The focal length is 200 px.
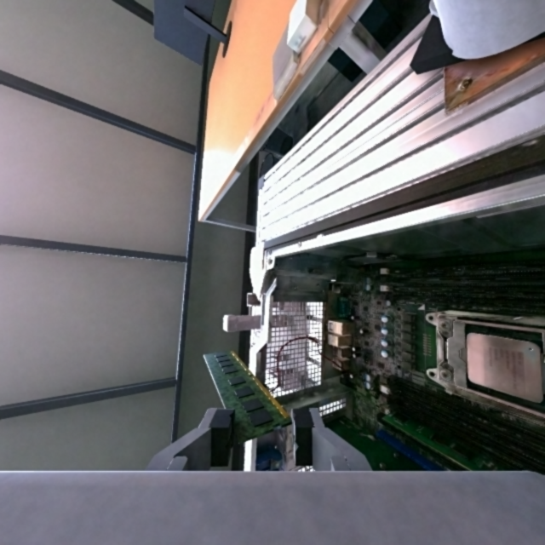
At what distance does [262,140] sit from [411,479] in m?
1.038

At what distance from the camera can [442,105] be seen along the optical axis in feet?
0.782

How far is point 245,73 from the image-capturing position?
1025 mm

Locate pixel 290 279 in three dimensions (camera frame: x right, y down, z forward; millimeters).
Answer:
(23, 9, 242)

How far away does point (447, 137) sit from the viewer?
9.20 inches

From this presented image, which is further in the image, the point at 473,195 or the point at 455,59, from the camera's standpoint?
the point at 455,59

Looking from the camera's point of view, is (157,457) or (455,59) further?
(455,59)

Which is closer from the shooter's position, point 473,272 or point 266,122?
point 473,272

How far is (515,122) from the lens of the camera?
7.10 inches

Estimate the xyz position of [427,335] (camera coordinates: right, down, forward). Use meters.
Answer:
(0.162, 0.067, 0.206)

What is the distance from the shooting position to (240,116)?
3.408ft

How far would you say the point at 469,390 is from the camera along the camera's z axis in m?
0.171

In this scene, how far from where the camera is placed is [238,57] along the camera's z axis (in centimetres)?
118.2

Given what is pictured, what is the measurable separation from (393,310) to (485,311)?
7.8 cm

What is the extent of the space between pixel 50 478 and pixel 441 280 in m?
0.282

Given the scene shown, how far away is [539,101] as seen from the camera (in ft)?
0.556

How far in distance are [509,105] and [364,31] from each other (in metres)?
0.577
